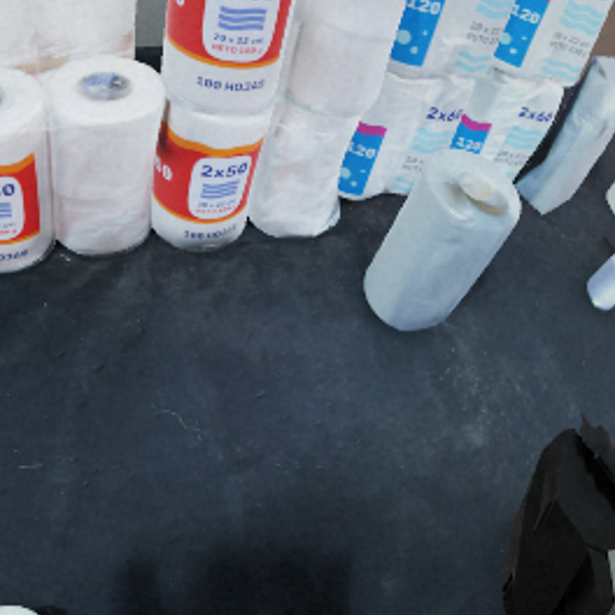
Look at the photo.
- How far away does the surface at [12, 143] sit from the point where this was shot in m? Round it. Leave out the unit.
= 0.37
- How far away does the paper towel pack at [231, 154] sit from the point where this was shot in m? Round it. Leave out the unit.
= 0.48
- How far away does the surface at [217, 548] sit from the point where this was shot in m? Round it. Leave out the unit.
= 0.43
- How far away does the surface at [553, 210] sit from the point where this was shot in m? Round it. Leave out the unit.
= 0.84
- How far away does the surface at [373, 50] sit from the point where this was shot in m? Round it. Leave out the unit.
= 0.44
- How far away does the surface at [481, 564] sit from the point where this was shot in m? Round it. Leave out the unit.
= 0.49
